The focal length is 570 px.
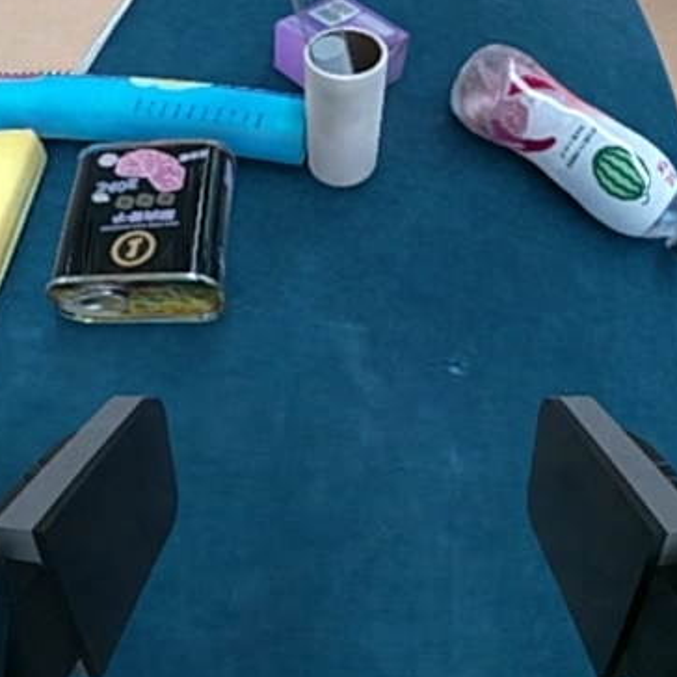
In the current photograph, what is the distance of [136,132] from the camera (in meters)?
0.336

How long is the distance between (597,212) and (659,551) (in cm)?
36.1

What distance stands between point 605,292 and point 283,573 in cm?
27.2

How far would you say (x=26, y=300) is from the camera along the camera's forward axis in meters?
0.314

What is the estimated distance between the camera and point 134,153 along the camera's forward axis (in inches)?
11.84

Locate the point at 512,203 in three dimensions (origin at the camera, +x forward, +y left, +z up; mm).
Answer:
(374, -119, 95)

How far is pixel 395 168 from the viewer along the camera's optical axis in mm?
374

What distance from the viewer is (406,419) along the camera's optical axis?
30.8 cm

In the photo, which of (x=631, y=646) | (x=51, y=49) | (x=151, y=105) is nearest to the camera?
(x=631, y=646)

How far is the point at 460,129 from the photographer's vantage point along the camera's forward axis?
15.58 inches

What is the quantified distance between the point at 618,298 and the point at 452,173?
0.467 feet

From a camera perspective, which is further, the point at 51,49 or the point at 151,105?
the point at 51,49

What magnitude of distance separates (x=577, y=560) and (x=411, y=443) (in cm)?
24.3

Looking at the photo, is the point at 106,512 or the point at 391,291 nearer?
the point at 106,512

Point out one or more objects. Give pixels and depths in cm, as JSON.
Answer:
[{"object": "black tin can", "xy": [121, 270], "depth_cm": 27.2}]

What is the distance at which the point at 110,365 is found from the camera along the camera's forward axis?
11.96 inches

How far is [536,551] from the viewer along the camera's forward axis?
0.286 m

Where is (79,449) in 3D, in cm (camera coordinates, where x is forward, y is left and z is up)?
(6.3, 3.2, -1.3)
